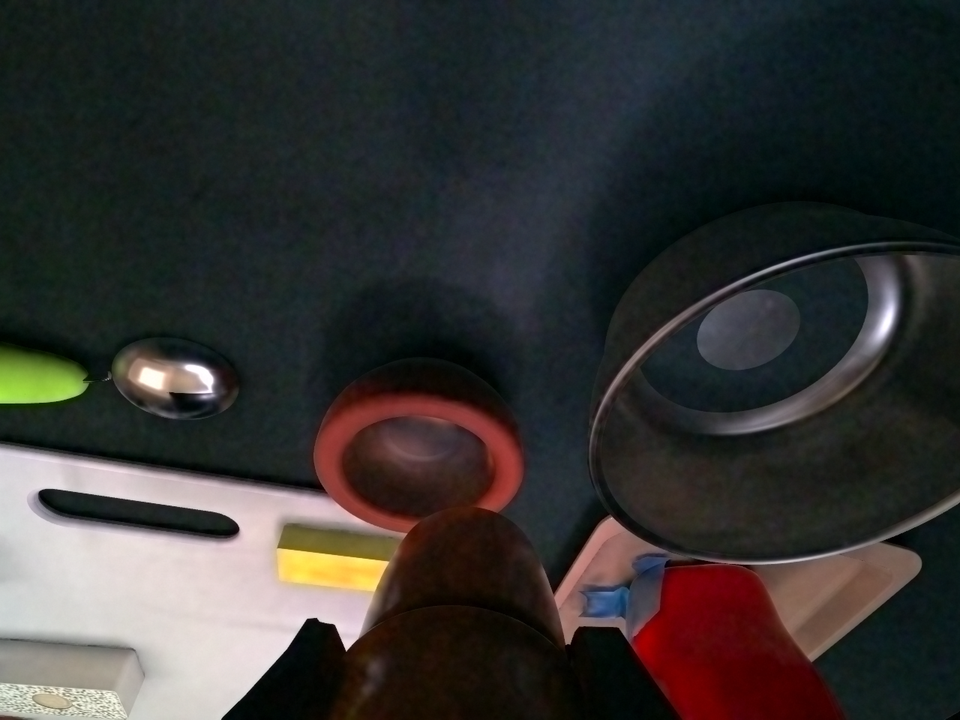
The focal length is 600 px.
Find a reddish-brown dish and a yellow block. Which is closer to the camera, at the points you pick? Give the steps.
Reddish-brown dish: at (416, 465), depth ~ 22.1 cm
Yellow block: at (351, 565), depth ~ 25.4 cm
Depths: 22.1 < 25.4
Answer: reddish-brown dish
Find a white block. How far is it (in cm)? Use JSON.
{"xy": [75, 691], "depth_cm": 30.8}
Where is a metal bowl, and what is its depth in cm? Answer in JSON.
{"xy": [895, 414], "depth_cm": 19.6}
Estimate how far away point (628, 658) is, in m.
0.09
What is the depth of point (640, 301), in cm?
16.0
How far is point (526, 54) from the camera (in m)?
0.15
